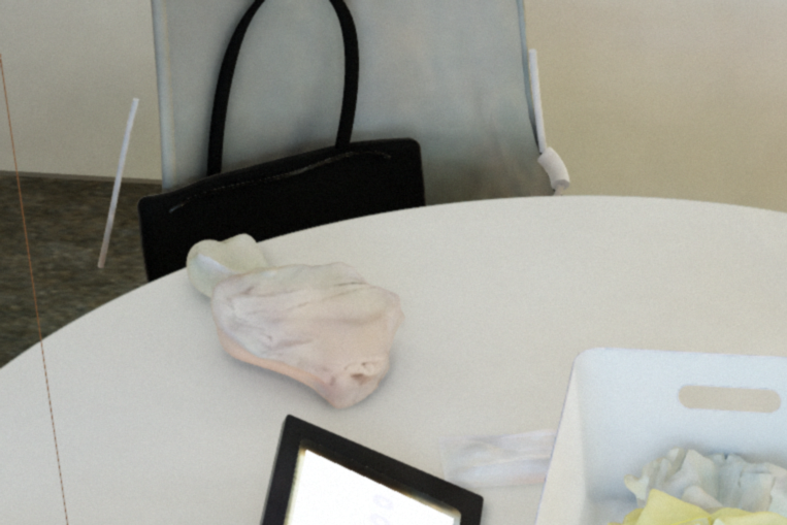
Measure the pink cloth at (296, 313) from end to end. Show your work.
True size ≈ 19.2 cm
Opposite edges: (226, 278), (388, 359)
Apparent size = √((388 - 226)² + (359 - 278)²) = 181 px
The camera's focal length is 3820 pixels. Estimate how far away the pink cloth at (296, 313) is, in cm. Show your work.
Distance = focal length · true size / apparent size = 3820 · 19.2 / 181 = 405.2 cm
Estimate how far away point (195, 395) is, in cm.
384.1
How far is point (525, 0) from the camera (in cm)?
525.1
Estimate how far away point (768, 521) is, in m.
3.462
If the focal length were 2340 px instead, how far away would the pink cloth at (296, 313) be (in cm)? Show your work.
Distance = focal length · true size / apparent size = 2340 · 19.2 / 181 = 248.2 cm
